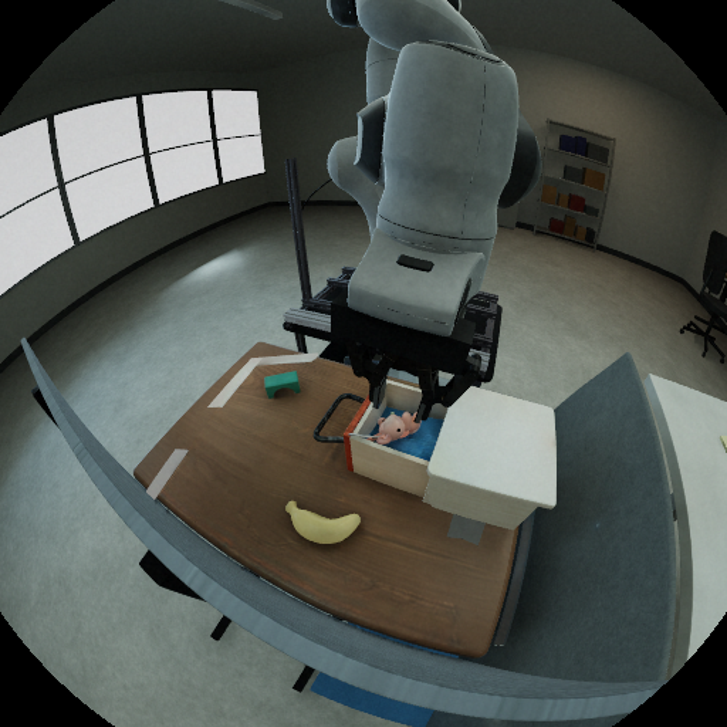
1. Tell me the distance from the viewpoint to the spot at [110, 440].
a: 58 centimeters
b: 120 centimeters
b
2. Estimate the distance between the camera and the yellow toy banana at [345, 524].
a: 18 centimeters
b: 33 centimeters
b
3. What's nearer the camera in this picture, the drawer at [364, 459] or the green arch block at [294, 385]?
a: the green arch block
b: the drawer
b
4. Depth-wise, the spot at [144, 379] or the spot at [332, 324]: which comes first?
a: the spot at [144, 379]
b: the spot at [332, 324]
b
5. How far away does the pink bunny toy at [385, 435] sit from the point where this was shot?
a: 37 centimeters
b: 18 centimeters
a
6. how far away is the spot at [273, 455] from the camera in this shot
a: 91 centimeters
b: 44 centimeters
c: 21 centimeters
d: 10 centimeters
b
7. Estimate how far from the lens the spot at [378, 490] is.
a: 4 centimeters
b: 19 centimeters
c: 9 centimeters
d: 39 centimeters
d
